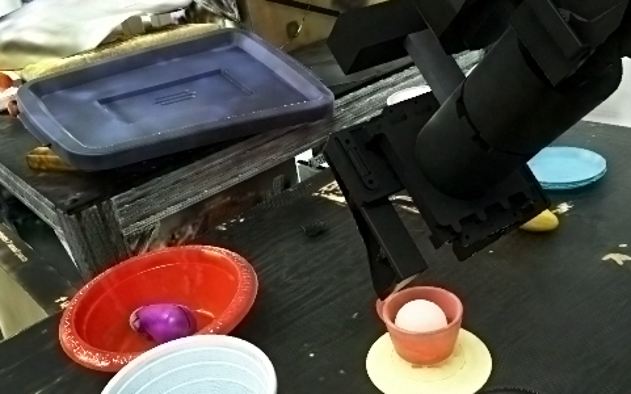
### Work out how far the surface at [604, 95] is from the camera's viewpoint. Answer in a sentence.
It's 11.8 in away.

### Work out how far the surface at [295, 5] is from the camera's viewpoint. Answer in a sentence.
It's 43.5 in away.

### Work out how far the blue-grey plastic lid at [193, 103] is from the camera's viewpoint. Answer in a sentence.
It's 32.2 in away.

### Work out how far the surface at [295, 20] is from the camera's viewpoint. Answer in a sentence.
It's 43.9 in away.

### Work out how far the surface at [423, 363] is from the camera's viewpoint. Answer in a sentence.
It's 18.1 in away.

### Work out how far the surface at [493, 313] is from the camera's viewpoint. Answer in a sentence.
It's 20.8 in away.

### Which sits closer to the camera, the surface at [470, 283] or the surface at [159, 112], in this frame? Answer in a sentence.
It looks like the surface at [470, 283] is nearer.

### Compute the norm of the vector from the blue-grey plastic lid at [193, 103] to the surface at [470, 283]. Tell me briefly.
Best guess: 17.3 in.

